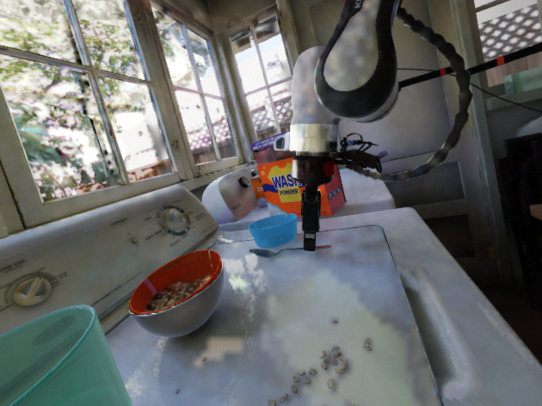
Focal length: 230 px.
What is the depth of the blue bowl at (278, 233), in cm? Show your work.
True span ≈ 10.2 cm
Opposite edges: (252, 236), (296, 225)
Span in pixels = √((296 − 252)² + (236 − 225)²) = 45 px
Depth = focal length × true span ÷ span in pixels = 230 × 10.2 ÷ 45 = 52.1 cm
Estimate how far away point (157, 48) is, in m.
1.092
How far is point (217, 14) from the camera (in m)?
1.567
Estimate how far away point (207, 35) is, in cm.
156.0
